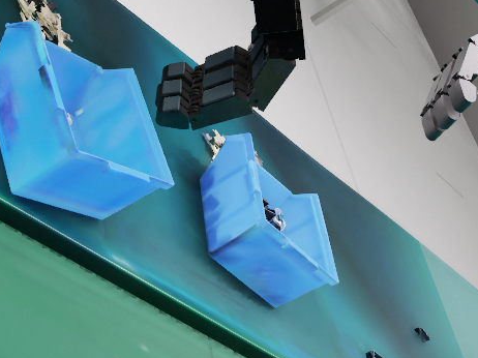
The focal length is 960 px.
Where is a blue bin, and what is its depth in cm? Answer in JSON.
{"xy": [62, 156], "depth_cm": 66.3}
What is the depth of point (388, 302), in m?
1.19
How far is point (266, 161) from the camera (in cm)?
112.2
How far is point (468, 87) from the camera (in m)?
1.10
